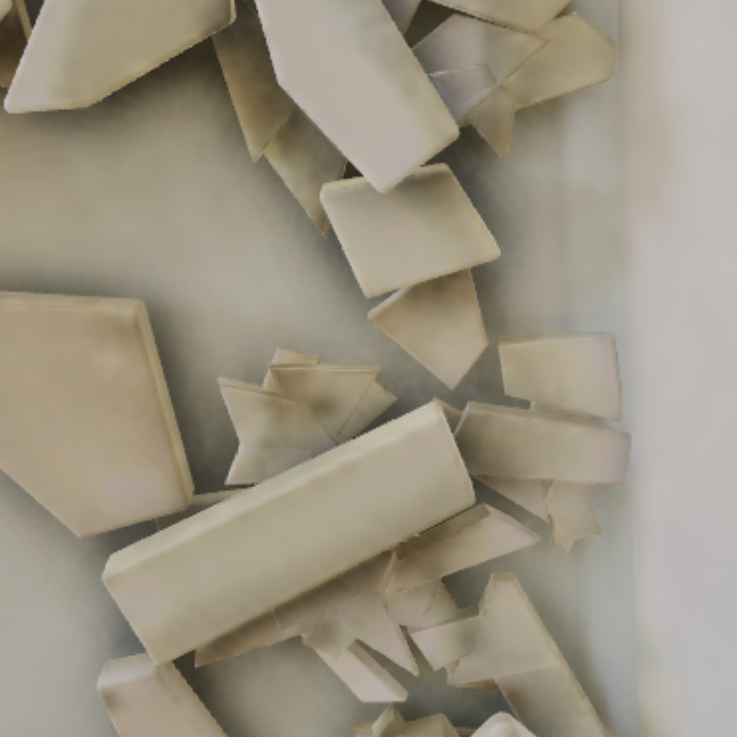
The beige offcut near x=80, y=426 sits 89 millimetres from the camera.
The range from the camera to the spot at x=541, y=342 is 89 millimetres.
In the real scene, the spot at x=666, y=445 and the beige offcut near x=80, y=426 are separated by 42 millimetres, point to point.
As far as I can tell, the spot at x=62, y=491 is 90 millimetres from the camera.
A string stretched from the spot at x=434, y=372 to the spot at x=185, y=14 would measure 30 millimetres.
The image puts the spot at x=666, y=445 at a depth of 88 millimetres.
